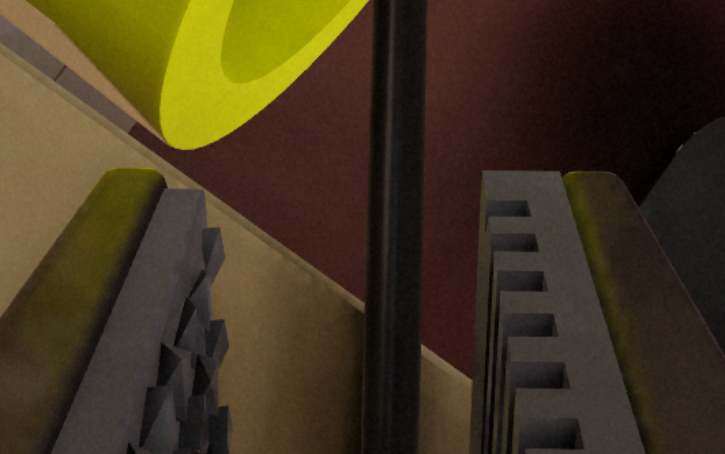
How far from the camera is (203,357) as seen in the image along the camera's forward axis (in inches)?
2.63

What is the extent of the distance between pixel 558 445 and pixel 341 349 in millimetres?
68

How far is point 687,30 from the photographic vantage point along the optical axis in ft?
3.495

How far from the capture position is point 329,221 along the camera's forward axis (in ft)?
3.458

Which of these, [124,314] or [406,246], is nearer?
[124,314]

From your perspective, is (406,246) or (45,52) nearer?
(406,246)

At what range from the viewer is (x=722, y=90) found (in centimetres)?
105.9

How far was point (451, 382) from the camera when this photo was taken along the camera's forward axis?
114 millimetres

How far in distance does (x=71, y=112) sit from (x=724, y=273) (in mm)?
934

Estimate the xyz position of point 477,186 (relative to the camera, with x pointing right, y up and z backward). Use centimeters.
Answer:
(9.2, 3.2, -105.5)

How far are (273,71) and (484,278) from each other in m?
0.146

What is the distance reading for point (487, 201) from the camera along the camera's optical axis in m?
0.065

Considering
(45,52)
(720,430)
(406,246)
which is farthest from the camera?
(45,52)

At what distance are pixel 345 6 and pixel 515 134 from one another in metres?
0.848

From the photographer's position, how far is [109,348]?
0.052 m

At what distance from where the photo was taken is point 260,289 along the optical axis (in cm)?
11.5

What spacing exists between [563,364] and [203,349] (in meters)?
0.024

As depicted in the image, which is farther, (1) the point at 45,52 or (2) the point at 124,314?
(1) the point at 45,52

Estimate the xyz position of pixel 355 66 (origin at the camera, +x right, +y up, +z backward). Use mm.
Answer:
(-6, 130, -1068)

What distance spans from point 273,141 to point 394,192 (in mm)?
957

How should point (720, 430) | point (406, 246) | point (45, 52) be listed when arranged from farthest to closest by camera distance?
1. point (45, 52)
2. point (406, 246)
3. point (720, 430)

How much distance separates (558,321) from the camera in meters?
0.053

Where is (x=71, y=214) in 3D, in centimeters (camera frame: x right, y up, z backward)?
(-2.6, 0.1, -11.6)
